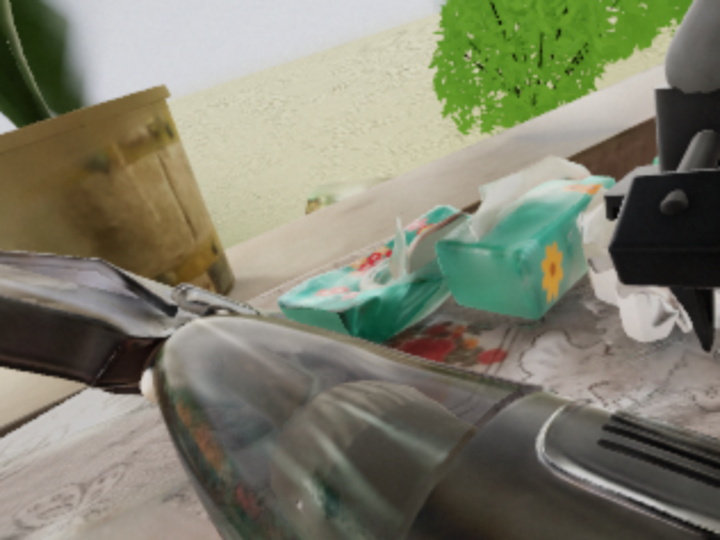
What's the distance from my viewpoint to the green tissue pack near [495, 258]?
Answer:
about 35.0 centimetres
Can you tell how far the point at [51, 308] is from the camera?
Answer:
about 30.2 centimetres
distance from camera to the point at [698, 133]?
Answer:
about 19.8 centimetres
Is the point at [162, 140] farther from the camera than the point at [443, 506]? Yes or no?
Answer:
yes
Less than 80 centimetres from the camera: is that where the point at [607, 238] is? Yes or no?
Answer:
yes
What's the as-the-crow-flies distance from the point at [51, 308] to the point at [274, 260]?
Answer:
about 49.8 centimetres
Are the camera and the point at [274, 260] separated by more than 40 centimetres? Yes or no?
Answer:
yes
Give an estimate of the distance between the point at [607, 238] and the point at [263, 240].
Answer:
about 65.0 centimetres
